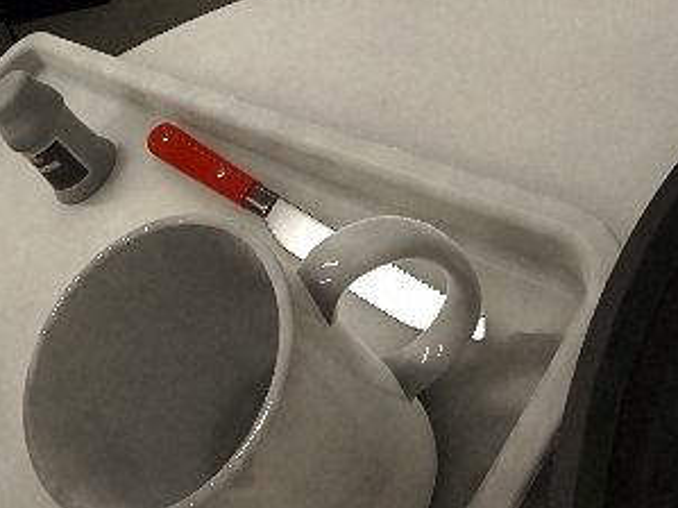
Guess how far the red handled knife at (307, 234) is from the lens. Reply in plain English. Answer: I'd say 28.9 centimetres.
Compared to the spot at pixel (298, 427), how much farther from the lens is the spot at pixel (663, 17)? Reply in plain English. Answer: Just about 12.9 centimetres.
Is the grey pepper shaker at (17, 98) out past 24 centimetres from the camera? Yes or no? Answer: Yes.
The white mug at (314, 447) — depth? Reply in plain English. Answer: The white mug at (314, 447) sits about 15.7 centimetres away.
Estimate the camera's range to the spot at pixel (443, 26). Reply in plain English. Answer: Estimated at 33.5 centimetres.
